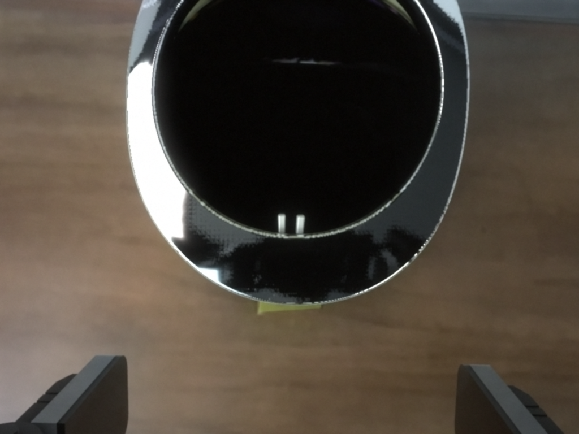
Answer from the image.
Looking through the camera, pixel (266, 186) is about 336mm away.
Looking at pixel (168, 216) and pixel (351, 33), what sits nearer the lens is pixel (168, 216).
Comparing how far pixel (513, 2) and pixel (307, 285) are from the camera, the nearer is pixel (307, 285).
Measured from the camera, pixel (327, 174) is 336mm away.
Along the camera's viewing axis, pixel (513, 73) is 347mm out.
The distance from pixel (513, 2) to pixel (168, 216) is 423mm.
